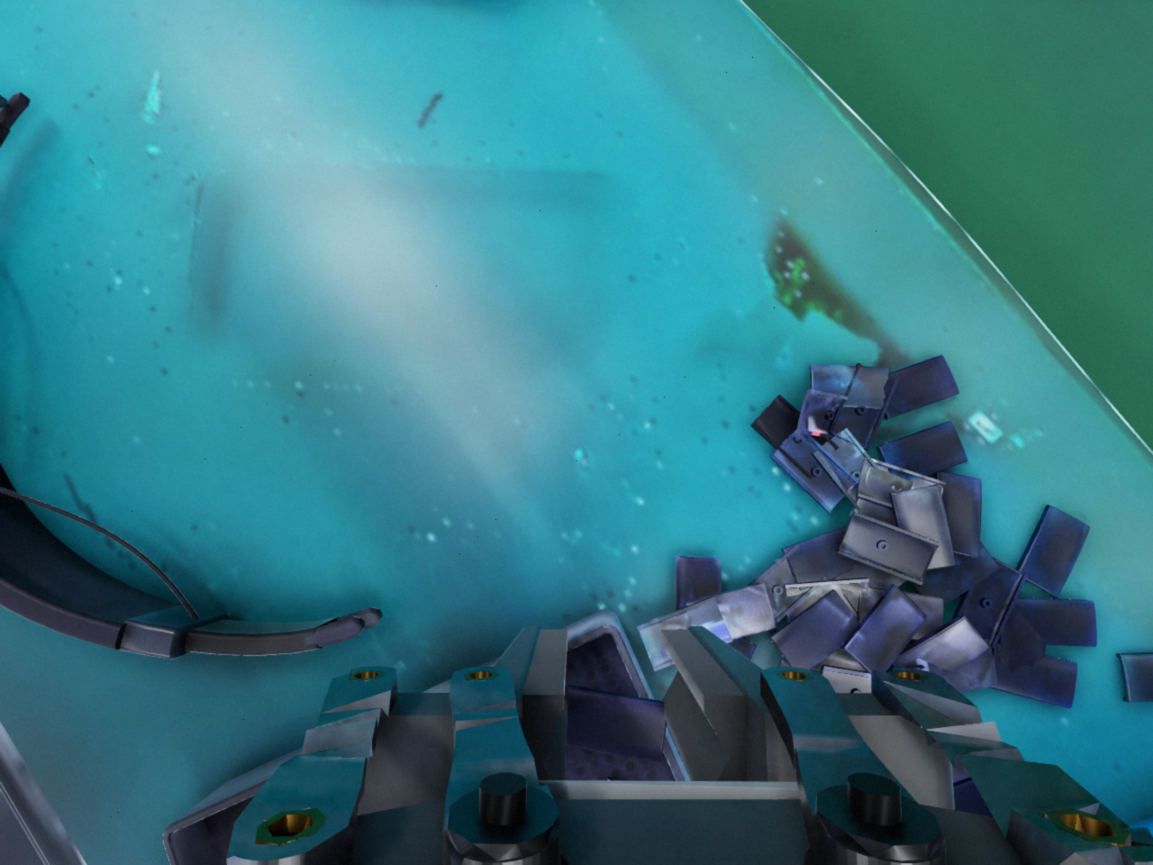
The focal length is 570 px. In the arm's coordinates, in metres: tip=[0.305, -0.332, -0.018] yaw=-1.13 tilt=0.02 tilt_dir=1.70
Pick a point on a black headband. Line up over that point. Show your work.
Black headband: pixel (77, 612)
Spot straight below the gripper: (610, 647)
Gap right in the picture ≈ -0.161 m
Gap up in the picture ≈ 0.013 m
Picture right, in the arm's axes = (cos(yaw), sin(yaw)) = (cos(-1.13), sin(-1.13)) = (0.427, -0.904)
Picture up, in the arm's axes = (-sin(yaw), cos(yaw)) = (0.904, 0.427)
Move = gap right × picture right + gap up × picture up = -0.161 × (0.427, -0.904) + 0.013 × (0.904, 0.427) = (-0.057, 0.151) m
Goal = tip + move = (0.305, -0.332) + (-0.057, 0.151) = (0.248, -0.181) m
Length of the move = √((-0.057)² + 0.151²) = 0.161 m
Lined up before moving (within 0.02 m)? 0.161 ≥ 0.02, so no
